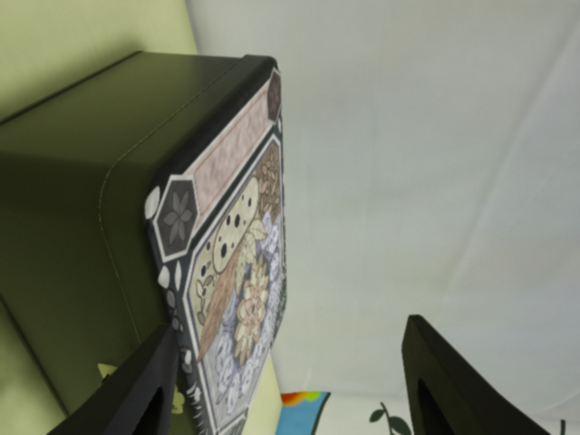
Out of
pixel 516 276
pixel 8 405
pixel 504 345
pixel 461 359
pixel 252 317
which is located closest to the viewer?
pixel 461 359

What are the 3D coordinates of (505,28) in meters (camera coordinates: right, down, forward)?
(0.115, -0.101, 0.233)

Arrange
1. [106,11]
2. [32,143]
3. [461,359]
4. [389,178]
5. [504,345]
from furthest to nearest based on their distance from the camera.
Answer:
[504,345] > [389,178] > [106,11] > [32,143] > [461,359]

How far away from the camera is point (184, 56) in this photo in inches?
7.83

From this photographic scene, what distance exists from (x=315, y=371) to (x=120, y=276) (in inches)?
21.78

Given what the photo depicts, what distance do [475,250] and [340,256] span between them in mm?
120

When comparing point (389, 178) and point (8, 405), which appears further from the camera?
point (389, 178)

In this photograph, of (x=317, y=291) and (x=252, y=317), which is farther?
(x=317, y=291)

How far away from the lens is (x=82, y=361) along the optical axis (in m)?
0.160

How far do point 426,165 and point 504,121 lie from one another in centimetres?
5.9

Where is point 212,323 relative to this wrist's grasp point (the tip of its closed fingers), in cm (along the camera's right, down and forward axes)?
(-2.9, 0.9, 4.7)

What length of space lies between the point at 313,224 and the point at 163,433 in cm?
28.5

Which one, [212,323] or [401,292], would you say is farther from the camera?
[401,292]

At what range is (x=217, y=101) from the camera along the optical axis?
149 mm

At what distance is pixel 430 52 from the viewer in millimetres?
249

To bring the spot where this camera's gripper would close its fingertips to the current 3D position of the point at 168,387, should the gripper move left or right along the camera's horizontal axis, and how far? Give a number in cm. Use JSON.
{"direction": "left", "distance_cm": 3.0}

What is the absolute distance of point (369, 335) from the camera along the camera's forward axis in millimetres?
522

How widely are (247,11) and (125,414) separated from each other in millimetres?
224

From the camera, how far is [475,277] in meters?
0.414

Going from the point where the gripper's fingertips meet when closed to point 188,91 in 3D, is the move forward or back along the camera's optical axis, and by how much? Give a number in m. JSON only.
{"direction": "forward", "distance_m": 0.046}

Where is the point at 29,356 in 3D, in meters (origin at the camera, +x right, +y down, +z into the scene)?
(-0.101, 0.054, 0.169)

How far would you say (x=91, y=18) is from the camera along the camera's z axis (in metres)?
0.176

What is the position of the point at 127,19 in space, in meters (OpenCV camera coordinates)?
(-0.074, -0.090, 0.198)

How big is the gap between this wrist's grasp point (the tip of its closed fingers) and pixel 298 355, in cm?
50.3

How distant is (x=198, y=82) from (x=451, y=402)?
14.0cm

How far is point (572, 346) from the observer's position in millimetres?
471

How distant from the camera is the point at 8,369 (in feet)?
0.524
